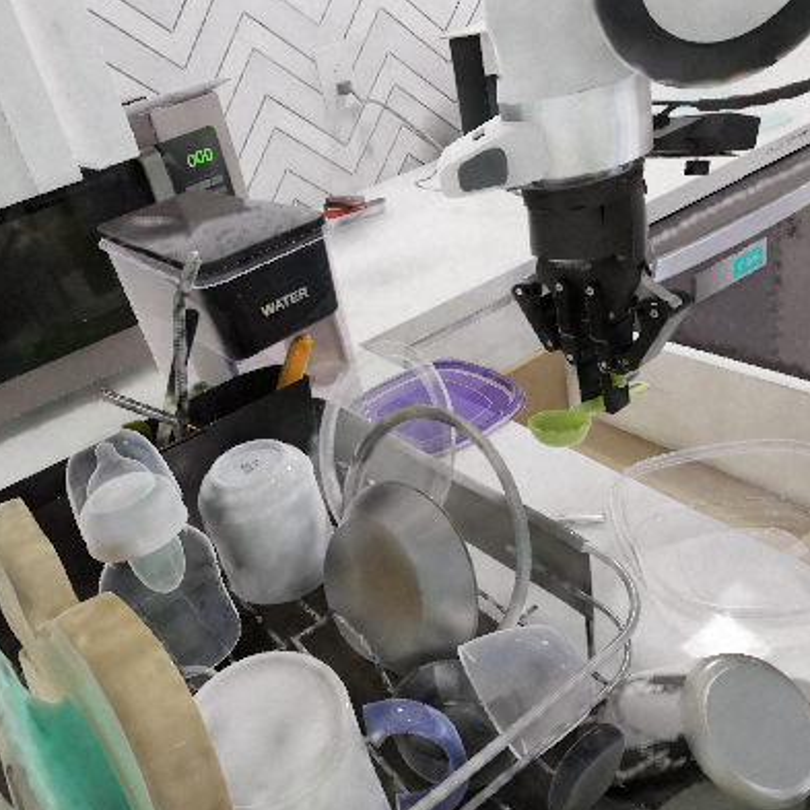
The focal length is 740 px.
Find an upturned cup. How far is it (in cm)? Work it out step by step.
Location: (264, 499)
Edges: (241, 443), (290, 599)
Size in the image = √((290 − 241)² + (599 − 443)²) = 164 px
True size ≈ 11.3 cm
Distance = focal length × true size / size in the image = 740 × 11.3 / 164 = 51.0 cm
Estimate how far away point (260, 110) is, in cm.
151.2
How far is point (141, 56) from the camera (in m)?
1.373
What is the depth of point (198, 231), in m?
0.645
